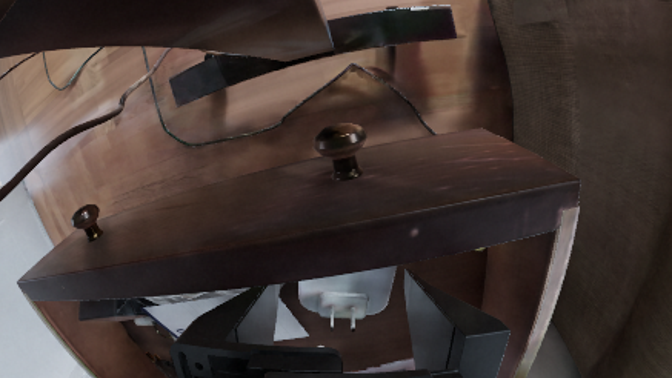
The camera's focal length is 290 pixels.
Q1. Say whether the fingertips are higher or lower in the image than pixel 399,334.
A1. higher

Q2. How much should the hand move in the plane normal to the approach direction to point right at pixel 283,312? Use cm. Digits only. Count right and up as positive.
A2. (-4.0, -3.5)

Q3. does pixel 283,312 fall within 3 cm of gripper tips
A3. no

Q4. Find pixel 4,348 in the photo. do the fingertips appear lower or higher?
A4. higher

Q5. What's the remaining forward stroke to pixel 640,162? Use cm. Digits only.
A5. 9.1

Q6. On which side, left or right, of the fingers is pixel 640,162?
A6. right

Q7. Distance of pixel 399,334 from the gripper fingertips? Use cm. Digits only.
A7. 9.2

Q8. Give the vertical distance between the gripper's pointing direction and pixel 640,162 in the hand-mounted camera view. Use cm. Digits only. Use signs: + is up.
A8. 10.2

